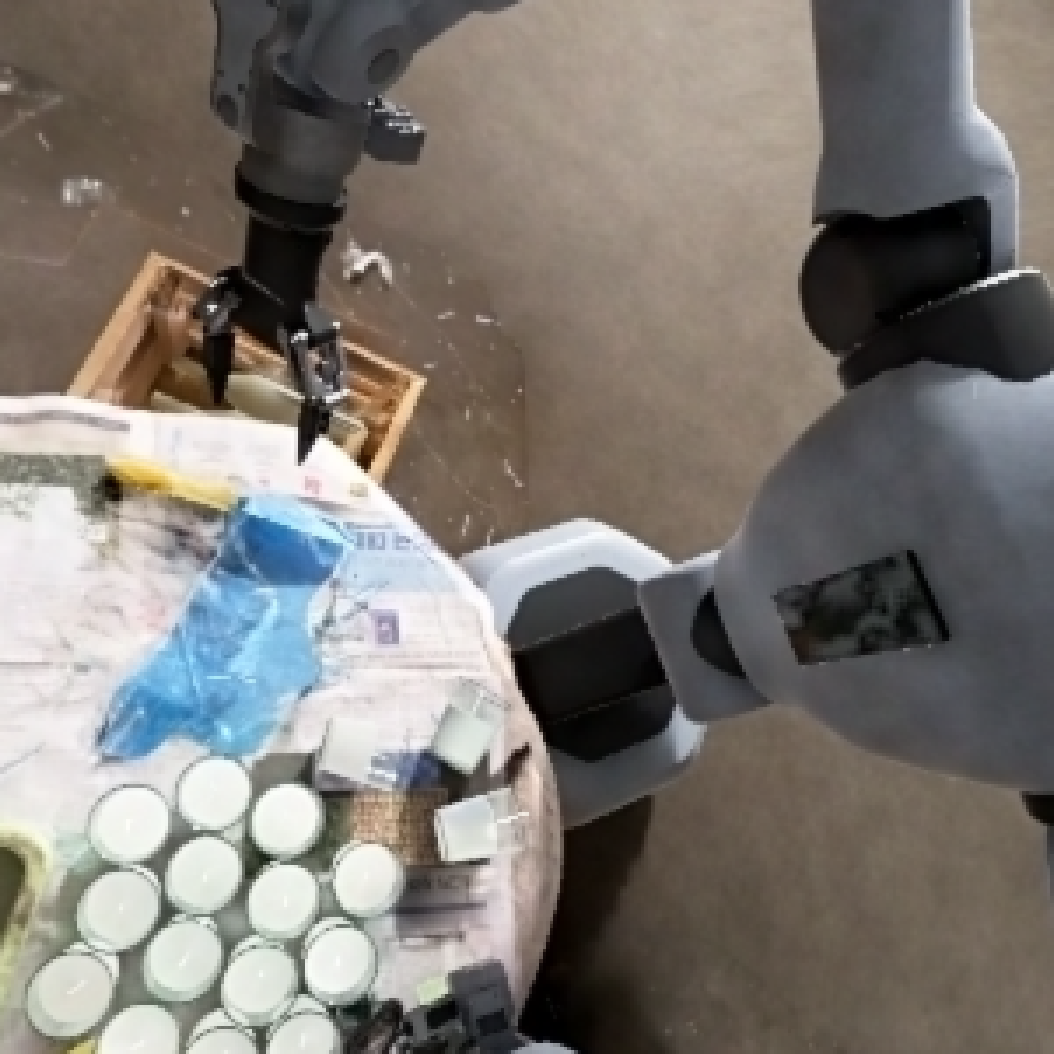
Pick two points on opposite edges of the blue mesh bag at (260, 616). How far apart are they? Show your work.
Actual size ≈ 27.6 cm
Endpoints: (181, 738), (327, 515)
Size in pixels = √((327 - 181)² + (738 - 515)²) = 267 px
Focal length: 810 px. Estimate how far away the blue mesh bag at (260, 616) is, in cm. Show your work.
Distance = focal length · actual size / size in pixels = 810 · 27.6 / 267 = 83.7 cm
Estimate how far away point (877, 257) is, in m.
0.520
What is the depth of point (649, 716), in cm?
140.8
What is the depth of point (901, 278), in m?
0.518
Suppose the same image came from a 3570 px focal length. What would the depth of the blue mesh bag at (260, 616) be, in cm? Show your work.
Distance = focal length · actual size / size in pixels = 3570 · 27.6 / 267 = 369.0 cm
